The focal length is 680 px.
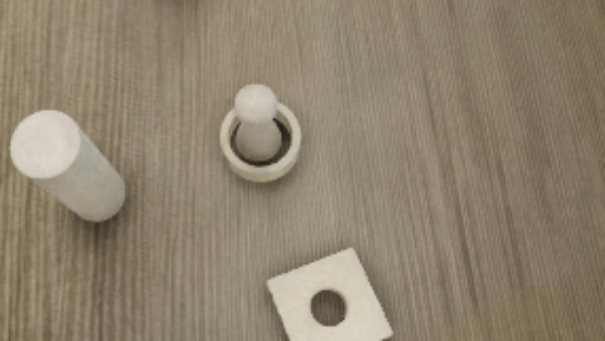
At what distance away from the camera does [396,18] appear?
0.383 metres

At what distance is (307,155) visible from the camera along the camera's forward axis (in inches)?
14.18

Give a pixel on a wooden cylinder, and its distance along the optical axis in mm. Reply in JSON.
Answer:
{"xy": [68, 178], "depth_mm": 269}

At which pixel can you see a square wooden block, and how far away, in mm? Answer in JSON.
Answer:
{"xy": [371, 329], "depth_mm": 328}

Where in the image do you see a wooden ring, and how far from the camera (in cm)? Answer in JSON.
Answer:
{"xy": [229, 119], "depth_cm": 34.6}

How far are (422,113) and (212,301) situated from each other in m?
0.147

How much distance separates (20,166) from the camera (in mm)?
259

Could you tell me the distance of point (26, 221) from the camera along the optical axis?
0.344m

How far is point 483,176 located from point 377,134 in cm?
5.6

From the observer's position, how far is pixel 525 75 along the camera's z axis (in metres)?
0.377

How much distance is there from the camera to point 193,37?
1.232ft

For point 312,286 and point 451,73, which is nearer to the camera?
point 312,286

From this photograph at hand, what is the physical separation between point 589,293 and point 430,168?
9.1 centimetres

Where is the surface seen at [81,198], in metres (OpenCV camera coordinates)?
(-0.100, 0.012, 0.297)

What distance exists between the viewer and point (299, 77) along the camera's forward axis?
372 millimetres

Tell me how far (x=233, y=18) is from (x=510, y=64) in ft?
0.501

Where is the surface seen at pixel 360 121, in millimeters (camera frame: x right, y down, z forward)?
(30, -27, 366)

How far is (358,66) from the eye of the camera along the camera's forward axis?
375mm

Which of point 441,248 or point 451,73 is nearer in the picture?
point 441,248
